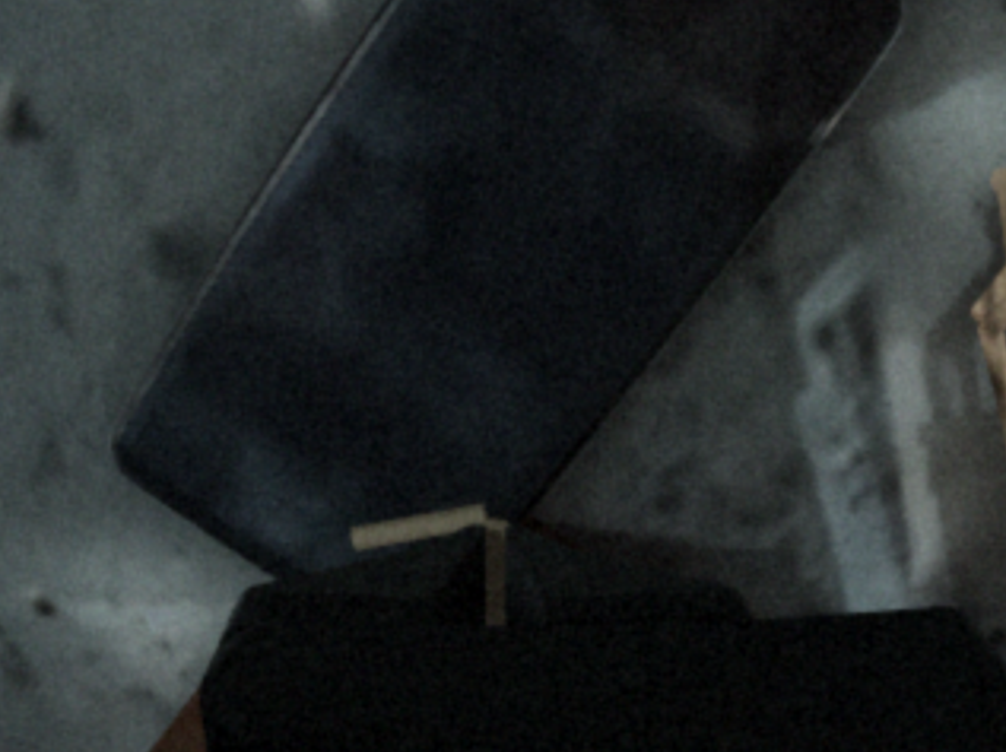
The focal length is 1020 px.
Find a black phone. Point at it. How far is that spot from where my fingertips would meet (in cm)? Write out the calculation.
Where the fingertips would meet: pixel (495, 560), depth ≈ 16.6 cm
Black phone: pixel (668, 90), depth ≈ 17.8 cm
Forward = object depth − fingertip depth = 17.8 − 16.6 = 1.2 cm
Right of the fingertips ≈ 3.1 cm
Down from the fingertips ≈ -8.1 cm
Straight-line distance = √(forward² + right² + down²) = √(1.2² + 3.1² + (-8.1)²) = 8.8 cm
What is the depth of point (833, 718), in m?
0.073
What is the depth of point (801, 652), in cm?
8.2
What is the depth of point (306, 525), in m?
0.200
